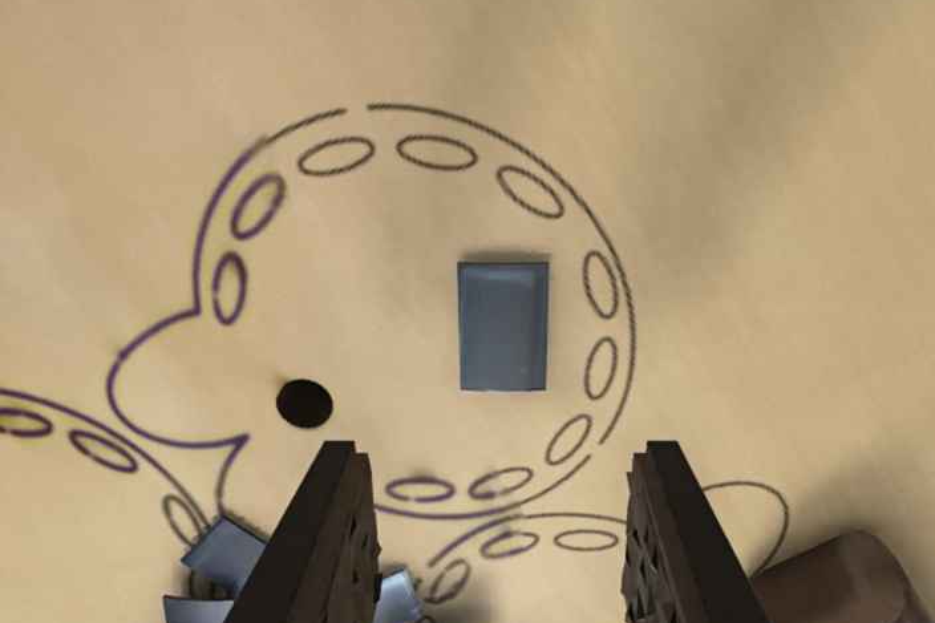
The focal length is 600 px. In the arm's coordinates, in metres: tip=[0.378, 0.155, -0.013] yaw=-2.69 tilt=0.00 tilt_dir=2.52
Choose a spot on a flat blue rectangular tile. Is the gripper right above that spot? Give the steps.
Flat blue rectangular tile: at (502, 360)
Where the gripper would land: (503, 402)
Gap right in the picture ~ 0.000 m
Gap up in the picture ~ 0.010 m
Picture right, in the arm's axes = (cos(yaw), sin(yaw)) = (cos(-2.69), sin(-2.69)) = (-0.900, -0.436)
Picture up, in the arm's axes = (-sin(yaw), cos(yaw)) = (0.436, -0.900)
Move = gap right * picture right + gap up * picture up = 0.000 * (-0.900, -0.436) + 0.010 * (0.436, -0.900) = (0.004, -0.009) m
Target = tip + move = (0.378, 0.155) + (0.004, -0.009) = (0.382, 0.146) m
Distance to move = sqrt(0.004**2 + (-0.009)**2) = 0.010 m
Lined up (within 0.02 m)? 0.010 < 0.02, so yes
